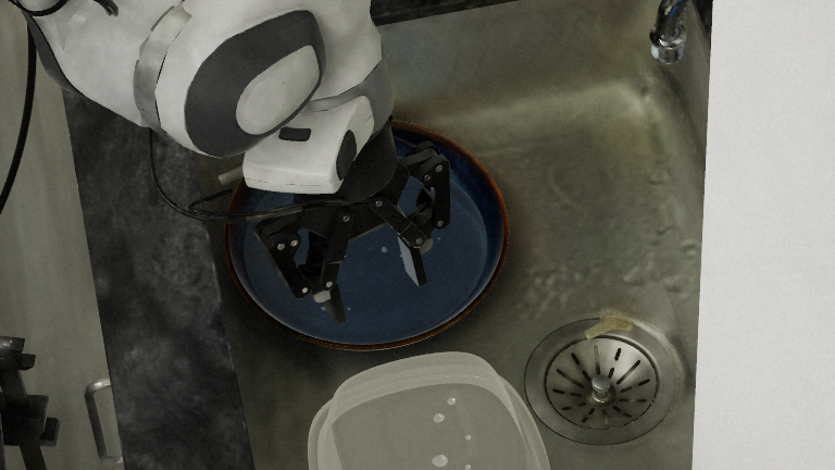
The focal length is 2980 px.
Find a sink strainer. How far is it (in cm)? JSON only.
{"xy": [619, 395], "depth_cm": 224.4}
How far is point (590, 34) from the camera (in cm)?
232.4
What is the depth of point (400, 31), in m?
2.279
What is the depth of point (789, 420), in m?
1.187
